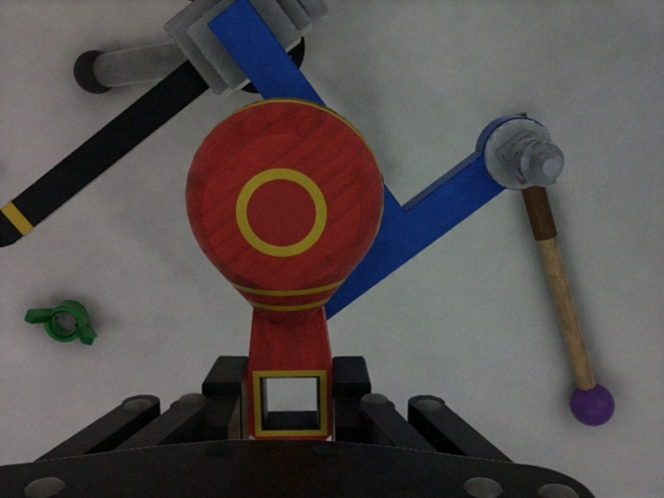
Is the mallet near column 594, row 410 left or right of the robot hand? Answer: Right, I think.
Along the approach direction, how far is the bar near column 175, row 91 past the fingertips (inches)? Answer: About 2.3 inches, forward only.
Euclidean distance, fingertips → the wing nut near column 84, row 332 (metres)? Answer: It's 0.205 metres.
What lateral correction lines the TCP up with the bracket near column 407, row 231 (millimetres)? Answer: Roughly 30 millimetres to the right for the bracket near column 407, row 231.
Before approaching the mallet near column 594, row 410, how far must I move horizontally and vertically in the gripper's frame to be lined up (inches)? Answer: To line the gripper up with the mallet near column 594, row 410 in its own frame, it should move 5.4 inches to the right and 3.1 inches down.
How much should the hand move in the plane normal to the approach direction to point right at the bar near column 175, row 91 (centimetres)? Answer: The in-plane displacement from the gripper axis to the bar near column 175, row 91 amounts to 3.6 centimetres to the left and 7.0 centimetres up.
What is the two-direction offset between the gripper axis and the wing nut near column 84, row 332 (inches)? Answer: In gripper coordinates, pointing the fingers straight at the wing nut near column 84, row 332 calls for a shift of 4.2 inches to the left and 1.4 inches down.
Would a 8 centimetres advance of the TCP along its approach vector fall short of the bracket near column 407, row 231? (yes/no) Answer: no
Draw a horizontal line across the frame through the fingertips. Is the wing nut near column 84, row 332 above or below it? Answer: In the frame, the wing nut near column 84, row 332 is above the fingertips.
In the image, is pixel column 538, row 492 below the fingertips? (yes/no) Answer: Yes.
